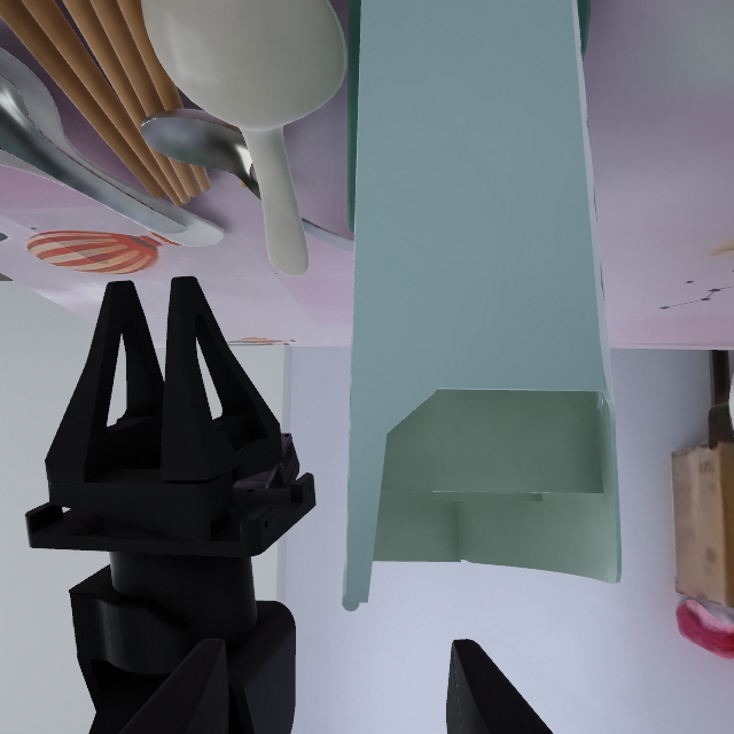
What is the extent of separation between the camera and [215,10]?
6.89 inches

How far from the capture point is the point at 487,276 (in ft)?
0.46

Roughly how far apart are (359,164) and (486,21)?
0.128 ft

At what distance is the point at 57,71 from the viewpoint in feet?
0.73

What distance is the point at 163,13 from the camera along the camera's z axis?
182 millimetres

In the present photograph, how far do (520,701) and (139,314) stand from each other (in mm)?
270

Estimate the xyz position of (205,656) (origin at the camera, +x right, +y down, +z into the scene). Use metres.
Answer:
(-0.020, 0.036, 0.095)

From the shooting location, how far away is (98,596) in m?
0.30

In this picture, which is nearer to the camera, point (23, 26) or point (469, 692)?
point (469, 692)

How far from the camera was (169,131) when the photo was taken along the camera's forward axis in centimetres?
25.2

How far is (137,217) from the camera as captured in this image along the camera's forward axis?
317 millimetres

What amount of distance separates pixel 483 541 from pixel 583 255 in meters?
0.18

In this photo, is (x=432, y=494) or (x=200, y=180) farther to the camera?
(x=200, y=180)

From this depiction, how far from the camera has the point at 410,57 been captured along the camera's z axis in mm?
147

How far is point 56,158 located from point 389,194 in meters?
0.17

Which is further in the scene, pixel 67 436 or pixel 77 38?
pixel 67 436

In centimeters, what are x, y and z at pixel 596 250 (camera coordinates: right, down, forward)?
(4.4, -2.2, 14.9)
